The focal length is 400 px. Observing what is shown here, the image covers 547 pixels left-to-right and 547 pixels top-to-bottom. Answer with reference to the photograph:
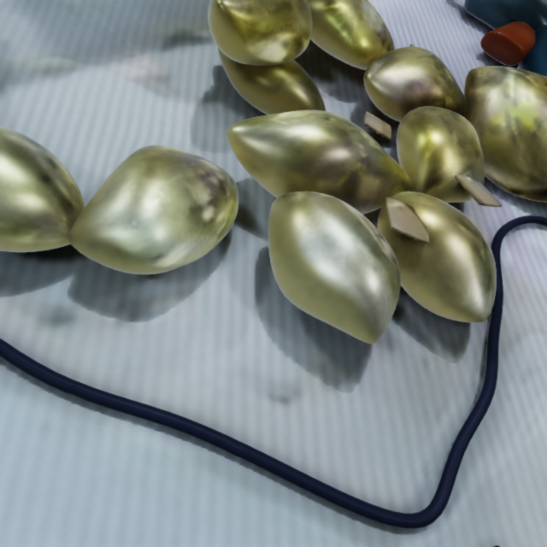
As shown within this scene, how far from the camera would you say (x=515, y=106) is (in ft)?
0.888

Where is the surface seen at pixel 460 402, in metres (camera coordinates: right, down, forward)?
(0.094, 0.065, 0.203)

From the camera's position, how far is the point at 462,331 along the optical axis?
22.5 cm

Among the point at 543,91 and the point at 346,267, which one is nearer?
the point at 346,267

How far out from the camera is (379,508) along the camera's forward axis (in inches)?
6.48

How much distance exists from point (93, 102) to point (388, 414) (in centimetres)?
23.8

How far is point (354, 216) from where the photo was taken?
0.587ft

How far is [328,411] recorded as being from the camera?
18.4cm

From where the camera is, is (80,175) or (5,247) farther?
(80,175)

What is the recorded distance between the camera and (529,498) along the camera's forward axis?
18.7 centimetres

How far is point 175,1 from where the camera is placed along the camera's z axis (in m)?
0.309

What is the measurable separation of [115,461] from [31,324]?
6.8 centimetres

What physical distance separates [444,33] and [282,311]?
0.355m

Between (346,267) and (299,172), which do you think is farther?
(299,172)

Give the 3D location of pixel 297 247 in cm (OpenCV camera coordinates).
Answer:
(1.0, -1.1, 17.3)

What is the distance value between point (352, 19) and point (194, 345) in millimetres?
243

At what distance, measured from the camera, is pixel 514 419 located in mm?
206
